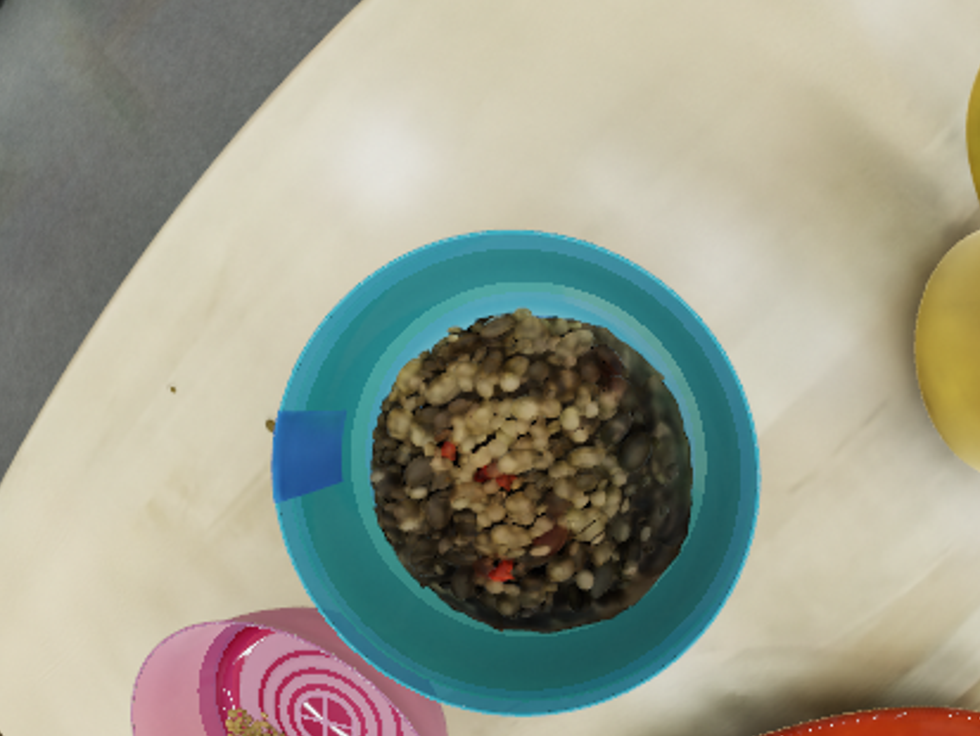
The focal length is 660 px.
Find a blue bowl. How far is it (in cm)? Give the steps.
Location: (435, 302)
Endpoints: (271, 473), (761, 473)
Size in pixels = 761 - 271 = 490 px
Physical size ≈ 12.2 cm
Distance from the camera = focal length · physical size / size in pixels = 660 · 12.2 / 490 = 16.4 cm
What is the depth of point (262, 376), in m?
0.224
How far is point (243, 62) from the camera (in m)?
1.238
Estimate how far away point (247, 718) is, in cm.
23.9
